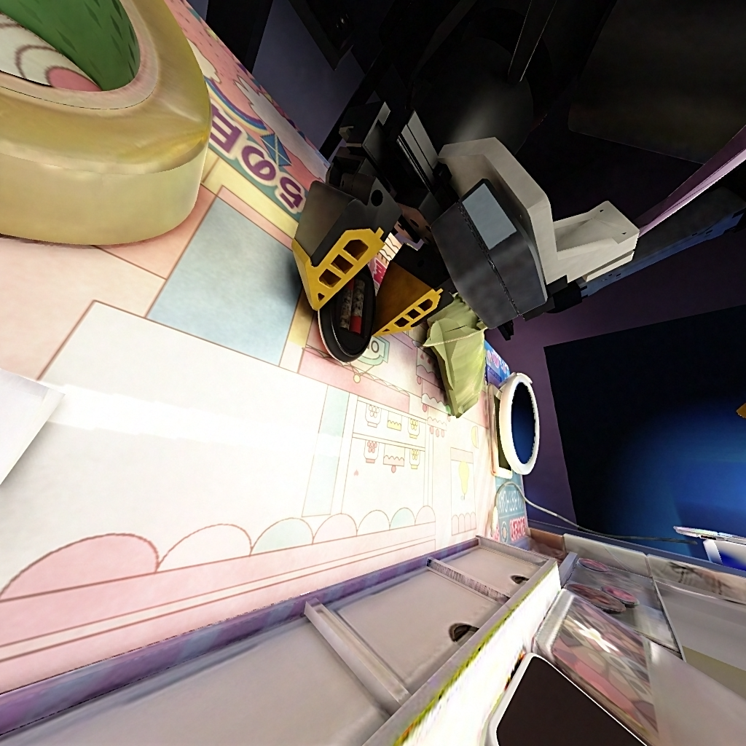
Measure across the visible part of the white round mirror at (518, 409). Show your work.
Physical size ≈ 16.8 cm
Edges: (518, 373), (520, 474)
Size in pixels = √((520 − 518)² + (474 − 373)²) = 101 px
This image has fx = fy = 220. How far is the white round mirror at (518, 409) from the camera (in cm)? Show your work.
Depth = focal length × physical size ÷ size in pixels = 220 × 16.8 ÷ 101 = 36.6 cm
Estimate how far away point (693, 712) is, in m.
0.125
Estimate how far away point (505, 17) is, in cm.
9.2
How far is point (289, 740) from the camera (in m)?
0.066
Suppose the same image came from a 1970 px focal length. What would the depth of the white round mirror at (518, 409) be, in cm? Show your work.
Depth = focal length × physical size ÷ size in pixels = 1970 × 16.8 ÷ 101 = 327.7 cm
